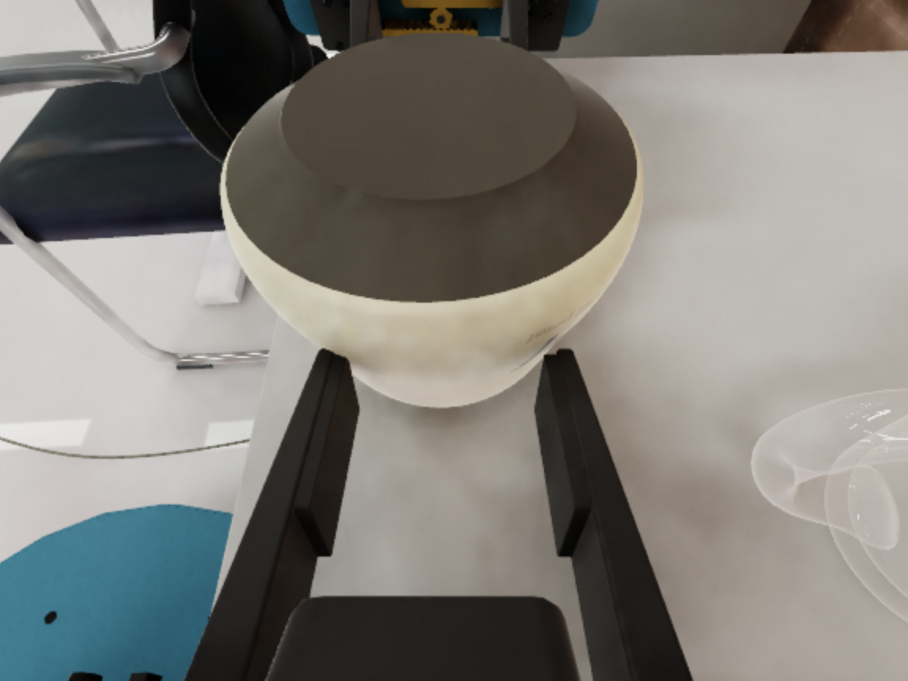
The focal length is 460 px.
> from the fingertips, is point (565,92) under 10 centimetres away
Yes
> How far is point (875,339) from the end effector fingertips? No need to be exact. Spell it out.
Eighteen centimetres
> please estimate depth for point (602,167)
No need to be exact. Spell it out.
Eleven centimetres
